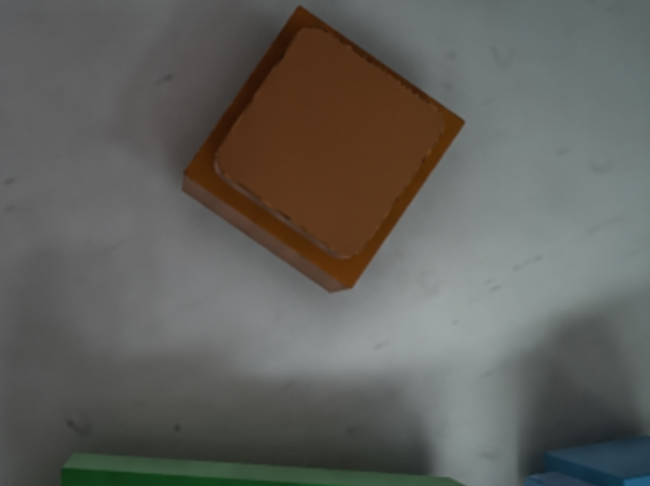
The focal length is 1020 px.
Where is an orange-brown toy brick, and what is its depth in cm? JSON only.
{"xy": [346, 123], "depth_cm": 15.2}
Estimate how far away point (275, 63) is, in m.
0.16
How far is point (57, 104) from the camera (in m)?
0.17
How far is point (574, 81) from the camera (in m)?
0.18
